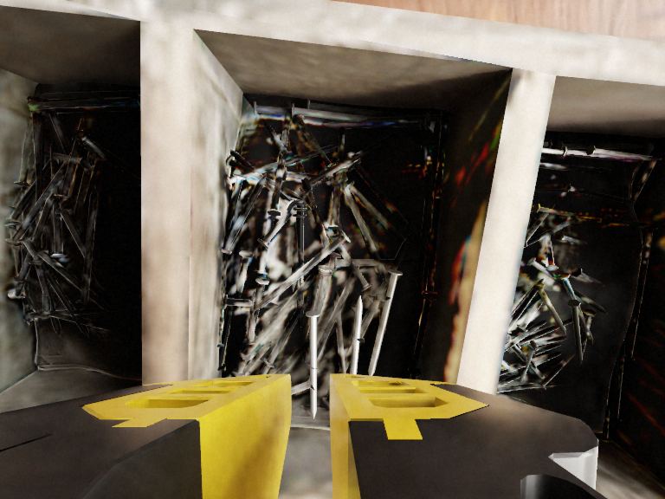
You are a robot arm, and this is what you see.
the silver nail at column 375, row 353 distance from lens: 118 mm.
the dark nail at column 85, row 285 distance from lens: 132 mm.
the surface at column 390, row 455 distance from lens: 30 mm.
